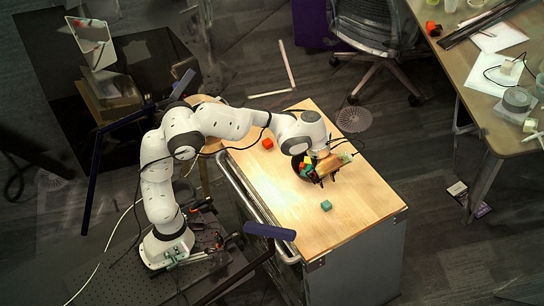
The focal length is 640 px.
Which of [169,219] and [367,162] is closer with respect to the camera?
[169,219]

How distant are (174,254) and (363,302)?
0.909 metres

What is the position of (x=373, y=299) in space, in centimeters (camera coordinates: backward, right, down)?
(-290.3, 45.8, 66.4)

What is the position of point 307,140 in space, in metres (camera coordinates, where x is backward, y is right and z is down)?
(-2.198, 0.121, -0.043)

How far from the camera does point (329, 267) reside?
2470 mm

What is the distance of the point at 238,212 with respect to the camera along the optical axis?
3097 millimetres

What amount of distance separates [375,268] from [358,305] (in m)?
0.263

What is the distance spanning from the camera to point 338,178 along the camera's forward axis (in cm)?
258.1

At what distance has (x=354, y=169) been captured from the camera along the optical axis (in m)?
2.603

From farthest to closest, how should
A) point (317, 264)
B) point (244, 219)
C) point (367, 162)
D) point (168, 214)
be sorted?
1. point (244, 219)
2. point (367, 162)
3. point (317, 264)
4. point (168, 214)

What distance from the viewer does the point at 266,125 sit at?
225.4 cm

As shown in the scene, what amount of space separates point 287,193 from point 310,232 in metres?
0.209

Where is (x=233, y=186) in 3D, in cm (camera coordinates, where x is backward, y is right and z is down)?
(-263.6, -15.8, 13.9)

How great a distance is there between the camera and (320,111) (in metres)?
2.829

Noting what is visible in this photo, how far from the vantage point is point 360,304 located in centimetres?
286.4

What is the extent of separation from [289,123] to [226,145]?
0.580 meters

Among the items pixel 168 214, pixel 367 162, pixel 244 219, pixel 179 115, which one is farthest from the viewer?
pixel 244 219

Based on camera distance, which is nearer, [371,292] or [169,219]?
[169,219]

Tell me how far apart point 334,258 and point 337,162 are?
40.8 cm

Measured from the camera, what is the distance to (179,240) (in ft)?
8.081

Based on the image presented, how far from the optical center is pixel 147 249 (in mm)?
2481

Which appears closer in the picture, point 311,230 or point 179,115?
point 179,115

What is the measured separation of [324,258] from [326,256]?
14 mm
